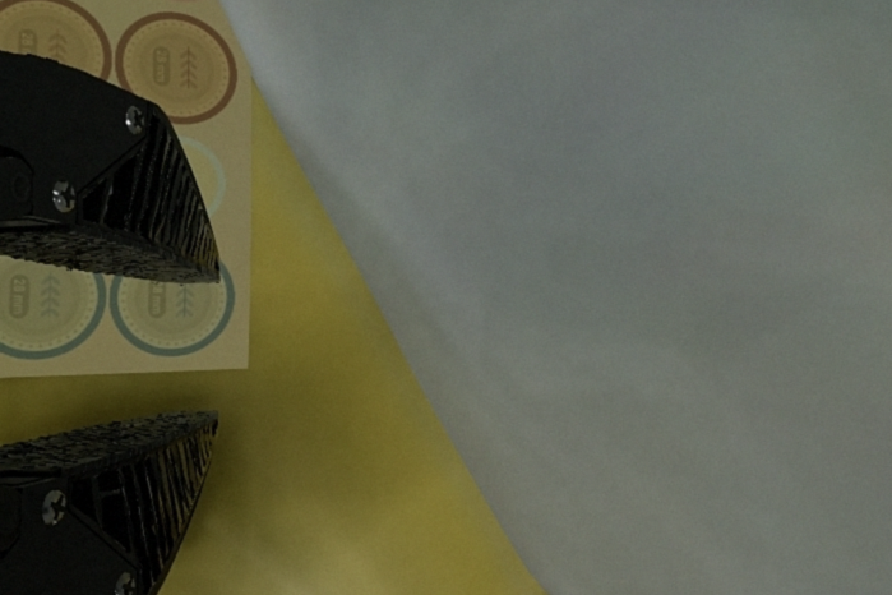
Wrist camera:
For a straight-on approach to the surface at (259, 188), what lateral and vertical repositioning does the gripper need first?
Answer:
0 cm to the right and 4 cm up
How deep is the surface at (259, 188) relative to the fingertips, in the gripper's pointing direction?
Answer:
2 cm
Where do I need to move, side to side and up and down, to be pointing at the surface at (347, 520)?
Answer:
2 cm to the right and 4 cm down
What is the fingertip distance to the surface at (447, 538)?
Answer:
9 cm
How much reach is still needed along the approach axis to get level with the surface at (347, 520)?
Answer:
3 cm
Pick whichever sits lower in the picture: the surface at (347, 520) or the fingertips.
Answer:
the surface at (347, 520)
